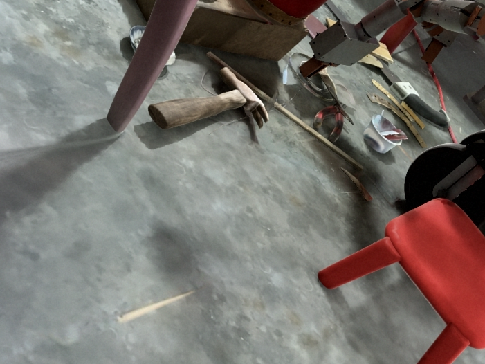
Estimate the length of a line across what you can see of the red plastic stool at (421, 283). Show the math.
Physical size ~ 22.0 cm
Opposite edges: (384, 233), (468, 345)
Size in the image = sqrt((468 - 384)**2 + (345 - 233)**2) = 140 px
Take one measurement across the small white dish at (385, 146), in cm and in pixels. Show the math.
Physical size ~ 7.5 cm
Opposite edges: (371, 120), (391, 148)
Size in the image = sqrt((391 - 371)**2 + (148 - 120)**2) = 34 px
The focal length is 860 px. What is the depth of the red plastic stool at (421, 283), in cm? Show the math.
Distance from the camera = focal length * physical size / size in the image = 860 * 22.0 / 140 = 135.1 cm
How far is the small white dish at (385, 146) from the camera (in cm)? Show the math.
Distance from the camera = focal length * physical size / size in the image = 860 * 7.5 / 34 = 189.7 cm
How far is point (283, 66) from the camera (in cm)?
185.9
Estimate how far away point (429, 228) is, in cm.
149.1
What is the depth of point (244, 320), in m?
1.257
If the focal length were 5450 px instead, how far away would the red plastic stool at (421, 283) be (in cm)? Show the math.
Distance from the camera = focal length * physical size / size in the image = 5450 * 22.0 / 140 = 856.4 cm
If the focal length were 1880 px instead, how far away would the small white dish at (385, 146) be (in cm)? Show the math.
Distance from the camera = focal length * physical size / size in the image = 1880 * 7.5 / 34 = 414.7 cm
